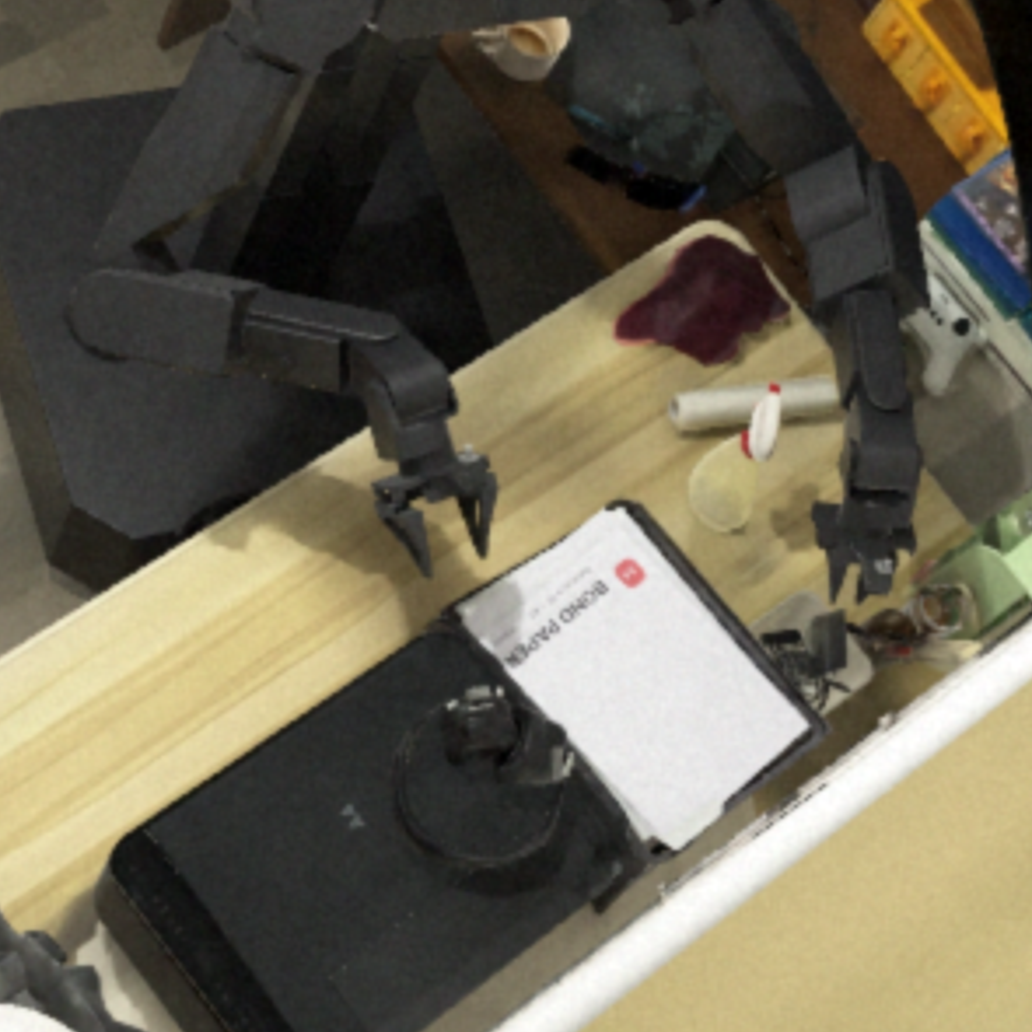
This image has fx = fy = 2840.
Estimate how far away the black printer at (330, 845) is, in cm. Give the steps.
Physical size ≈ 31.8 cm
Edges: (257, 745), (450, 1009)
Size in the image = √((450 − 257)² + (1009 − 745)²) = 327 px
Distance from the camera = focal length × physical size / size in the image = 2840 × 31.8 / 327 = 276.2 cm
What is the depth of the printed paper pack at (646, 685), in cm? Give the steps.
Physical size ≈ 28.8 cm
Edges: (549, 582), (741, 786)
Size in the image = √((741 − 549)² + (786 − 582)²) = 280 px
Distance from the camera = focal length × physical size / size in the image = 2840 × 28.8 / 280 = 292.1 cm
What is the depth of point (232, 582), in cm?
298.9
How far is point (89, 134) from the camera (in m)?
3.67
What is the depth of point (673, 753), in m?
2.89
